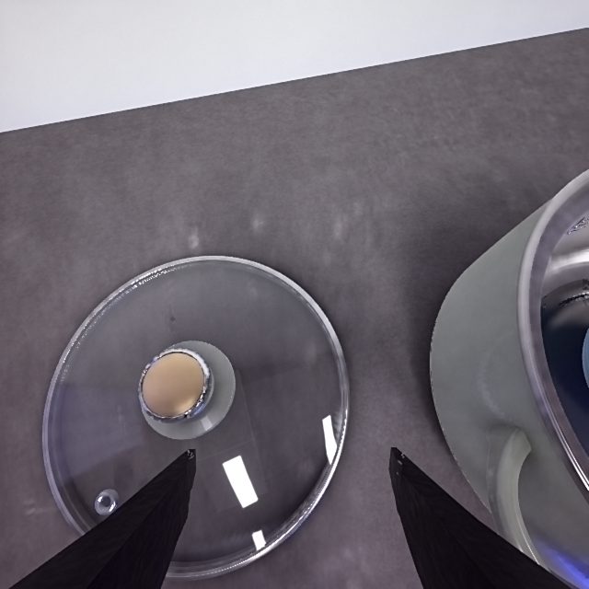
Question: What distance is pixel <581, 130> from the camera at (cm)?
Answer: Approx. 34.7 cm.

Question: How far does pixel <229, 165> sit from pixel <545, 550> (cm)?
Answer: Approx. 37.8 cm.

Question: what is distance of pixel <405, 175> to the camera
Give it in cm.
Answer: Approx. 33.1 cm.

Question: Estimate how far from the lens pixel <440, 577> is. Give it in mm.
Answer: Approx. 86 mm.

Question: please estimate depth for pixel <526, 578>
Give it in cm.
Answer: Approx. 6.9 cm.

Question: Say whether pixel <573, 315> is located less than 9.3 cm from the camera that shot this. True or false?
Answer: False.

